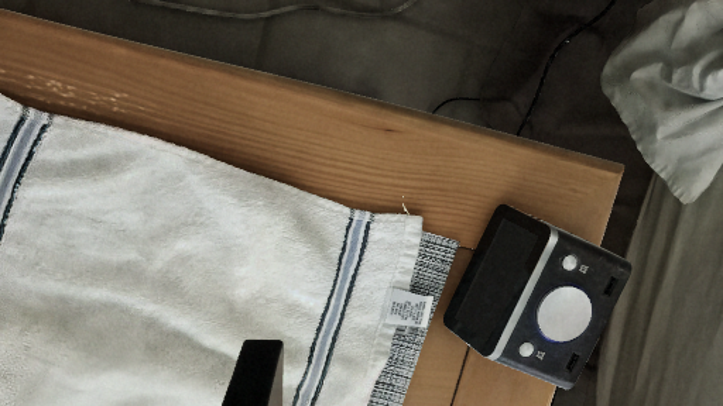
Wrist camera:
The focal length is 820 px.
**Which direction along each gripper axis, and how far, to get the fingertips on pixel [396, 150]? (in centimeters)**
0.6 cm left, 3.2 cm down, 40.4 cm forward

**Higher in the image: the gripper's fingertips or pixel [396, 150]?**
pixel [396, 150]

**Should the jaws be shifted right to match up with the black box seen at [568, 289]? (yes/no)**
yes

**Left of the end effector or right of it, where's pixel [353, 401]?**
left

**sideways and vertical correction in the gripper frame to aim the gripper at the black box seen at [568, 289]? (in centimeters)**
10.7 cm right, 11.7 cm down

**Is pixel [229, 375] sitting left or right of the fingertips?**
left

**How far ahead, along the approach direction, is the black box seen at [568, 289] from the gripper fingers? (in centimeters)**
35.8 cm

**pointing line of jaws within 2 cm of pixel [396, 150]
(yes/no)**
no

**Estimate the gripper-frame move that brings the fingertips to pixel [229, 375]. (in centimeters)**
12.0 cm left, 18.1 cm down, 36.0 cm forward

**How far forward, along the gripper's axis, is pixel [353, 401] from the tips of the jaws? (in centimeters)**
38.0 cm

